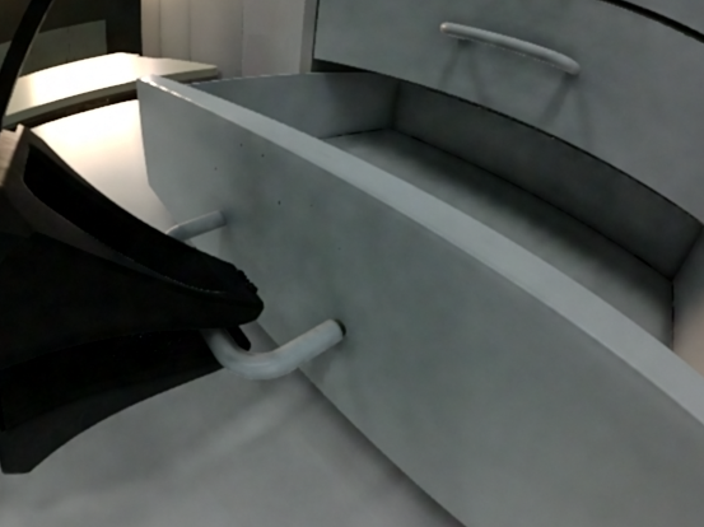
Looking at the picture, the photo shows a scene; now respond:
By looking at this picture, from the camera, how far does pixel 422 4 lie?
16.8 cm

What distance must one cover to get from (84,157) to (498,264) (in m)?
0.41

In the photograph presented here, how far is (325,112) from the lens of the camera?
27.8 centimetres

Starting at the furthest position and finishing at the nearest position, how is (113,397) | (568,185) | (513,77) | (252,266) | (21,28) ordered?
(568,185) > (513,77) > (252,266) > (113,397) > (21,28)

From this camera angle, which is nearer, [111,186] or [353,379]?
[353,379]

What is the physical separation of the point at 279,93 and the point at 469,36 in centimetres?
15.1

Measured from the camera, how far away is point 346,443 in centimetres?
12.3

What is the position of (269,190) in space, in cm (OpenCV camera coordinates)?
(-2.2, -2.0, 9.2)

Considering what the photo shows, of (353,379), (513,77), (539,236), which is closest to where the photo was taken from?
(353,379)

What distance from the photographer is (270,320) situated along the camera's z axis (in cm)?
12.3

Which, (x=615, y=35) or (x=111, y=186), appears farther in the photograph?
(x=111, y=186)

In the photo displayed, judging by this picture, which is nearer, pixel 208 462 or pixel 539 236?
pixel 208 462

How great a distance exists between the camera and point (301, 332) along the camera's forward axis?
0.11 metres

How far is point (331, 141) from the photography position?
0.29 m

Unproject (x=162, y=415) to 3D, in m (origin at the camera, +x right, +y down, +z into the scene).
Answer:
(-0.074, 0.061, 0.117)

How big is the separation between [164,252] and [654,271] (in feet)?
1.00

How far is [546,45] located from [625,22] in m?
0.04

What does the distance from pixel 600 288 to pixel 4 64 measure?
249mm

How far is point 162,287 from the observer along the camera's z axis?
0.191 ft

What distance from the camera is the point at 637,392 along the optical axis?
0.126 feet

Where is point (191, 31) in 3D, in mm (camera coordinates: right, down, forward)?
(-529, -787, 930)

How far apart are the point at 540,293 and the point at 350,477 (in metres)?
0.10

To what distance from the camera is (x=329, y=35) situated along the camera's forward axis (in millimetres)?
226
